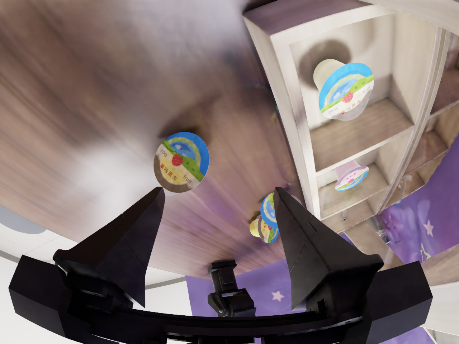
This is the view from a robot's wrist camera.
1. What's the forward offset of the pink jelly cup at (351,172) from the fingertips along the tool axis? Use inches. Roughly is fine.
3 in
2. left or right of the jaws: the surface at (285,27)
Right
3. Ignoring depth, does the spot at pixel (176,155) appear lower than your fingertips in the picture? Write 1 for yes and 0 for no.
0
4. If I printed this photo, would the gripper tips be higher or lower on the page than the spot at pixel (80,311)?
Higher
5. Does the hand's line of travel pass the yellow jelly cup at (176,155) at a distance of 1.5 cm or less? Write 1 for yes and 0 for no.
0
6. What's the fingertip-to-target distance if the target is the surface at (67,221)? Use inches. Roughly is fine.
10 in
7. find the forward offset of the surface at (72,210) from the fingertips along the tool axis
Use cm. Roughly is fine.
4 cm
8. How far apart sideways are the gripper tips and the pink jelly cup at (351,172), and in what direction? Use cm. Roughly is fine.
Right 14 cm
